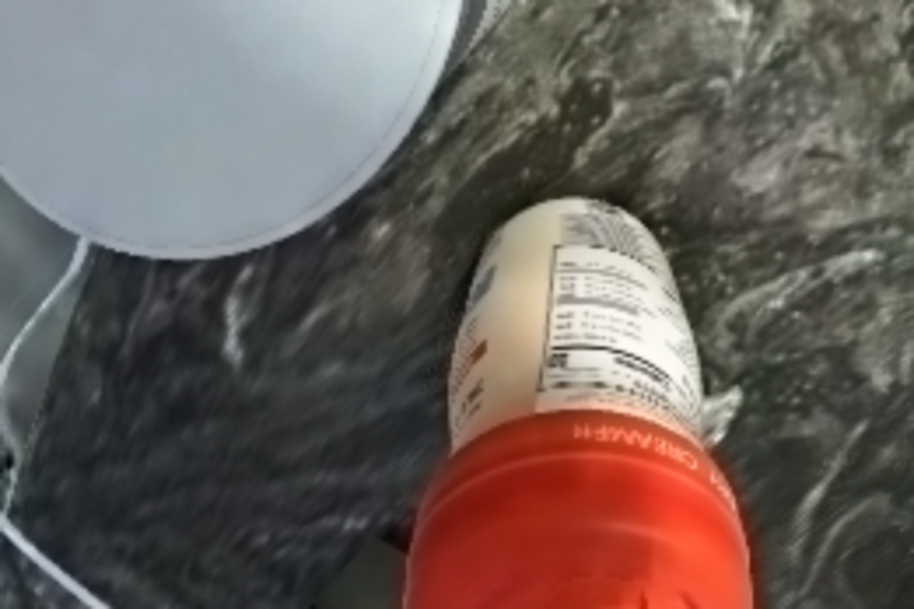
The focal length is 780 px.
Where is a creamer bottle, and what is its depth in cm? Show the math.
Location: (590, 264)
Endpoints: (459, 330), (689, 323)
Span in pixels = √((689 − 459)² + (330 − 323)²) = 230 px
True span ≈ 6.4 cm
Distance = focal length × true span ÷ span in pixels = 780 × 6.4 ÷ 230 = 21.7 cm
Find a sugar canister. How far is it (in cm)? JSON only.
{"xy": [106, 8], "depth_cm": 7.4}
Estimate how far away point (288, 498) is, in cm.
35.4
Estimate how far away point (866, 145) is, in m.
0.258
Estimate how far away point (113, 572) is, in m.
0.388
